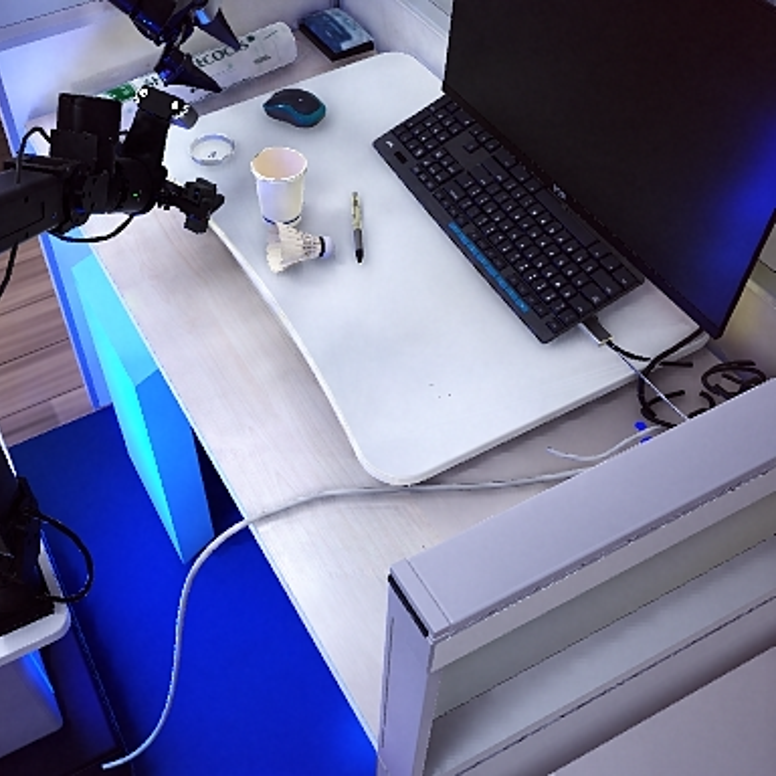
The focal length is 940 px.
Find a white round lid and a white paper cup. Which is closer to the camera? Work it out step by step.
White round lid: at (209, 144), depth ~ 138.5 cm
White paper cup: at (287, 190), depth ~ 120.2 cm
Compare the depths: 120.2 < 138.5
Answer: white paper cup
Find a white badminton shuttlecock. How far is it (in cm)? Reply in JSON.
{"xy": [294, 253], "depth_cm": 117.7}
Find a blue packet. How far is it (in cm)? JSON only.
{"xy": [334, 33], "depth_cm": 159.8}
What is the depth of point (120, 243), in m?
1.347
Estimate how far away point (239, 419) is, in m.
1.130
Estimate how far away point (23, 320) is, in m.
2.326
